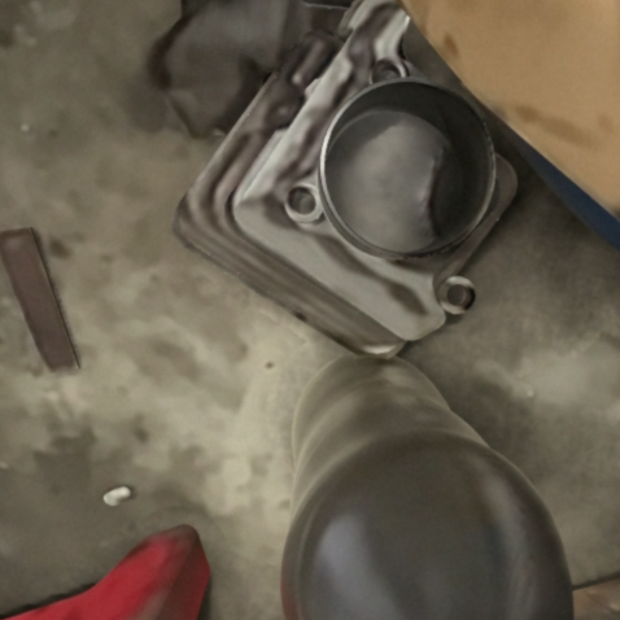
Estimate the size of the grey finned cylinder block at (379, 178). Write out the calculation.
Real size ≈ 13.0 cm
Endpoints: (284, 309), (446, 86)
Apparent size = sqrt((446 - 284)^2 + (309 - 86)^2) = 276 px
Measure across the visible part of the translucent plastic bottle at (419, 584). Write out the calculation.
Real size ≈ 7.6 cm
Endpoints: (281, 601), (569, 567)
Apparent size = sqrt((569 - 281)^2 + (601 - 567)^2) = 290 px
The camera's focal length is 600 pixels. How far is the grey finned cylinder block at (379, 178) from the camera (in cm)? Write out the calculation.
Depth = focal length * real size / apparent size = 600 * 13.0 / 276 = 28.3 cm
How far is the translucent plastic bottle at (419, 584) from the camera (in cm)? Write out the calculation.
Depth = focal length * real size / apparent size = 600 * 7.6 / 290 = 15.7 cm
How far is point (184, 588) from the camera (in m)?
0.34
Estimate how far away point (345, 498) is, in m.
0.16
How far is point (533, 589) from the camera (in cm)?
13.9
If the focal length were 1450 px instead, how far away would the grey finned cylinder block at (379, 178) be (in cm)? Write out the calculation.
Depth = focal length * real size / apparent size = 1450 * 13.0 / 276 = 68.3 cm
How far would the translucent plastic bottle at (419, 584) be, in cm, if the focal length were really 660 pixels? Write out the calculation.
Depth = focal length * real size / apparent size = 660 * 7.6 / 290 = 17.3 cm
